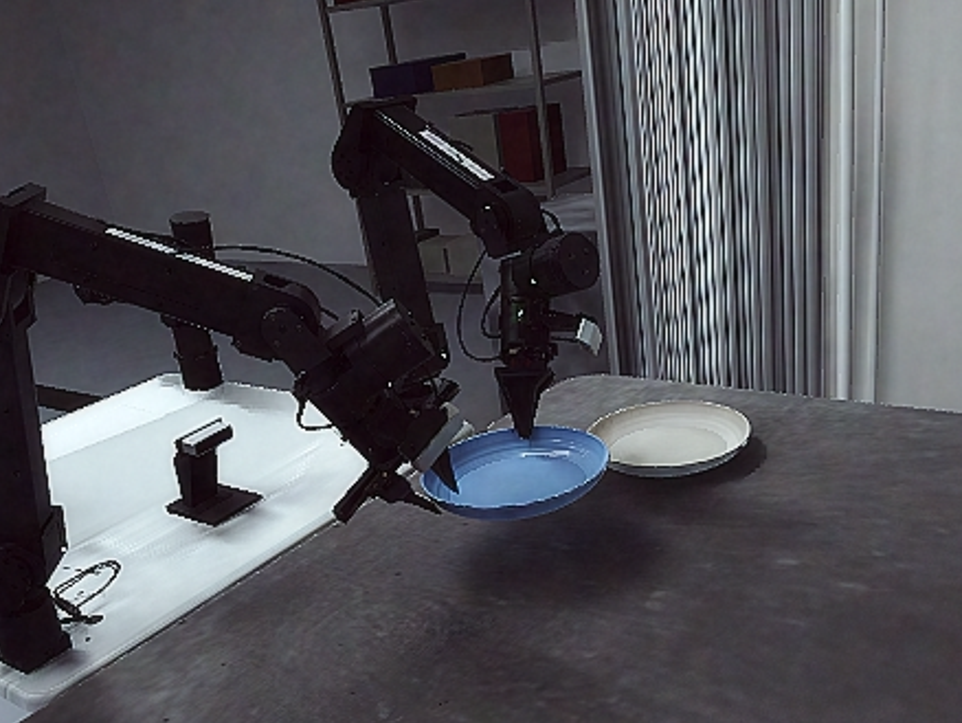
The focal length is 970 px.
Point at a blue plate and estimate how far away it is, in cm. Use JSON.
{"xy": [580, 460], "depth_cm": 105.0}
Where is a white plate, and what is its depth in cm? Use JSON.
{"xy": [675, 453], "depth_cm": 118.4}
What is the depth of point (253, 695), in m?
0.867
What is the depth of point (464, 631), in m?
0.909
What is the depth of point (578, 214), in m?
2.929
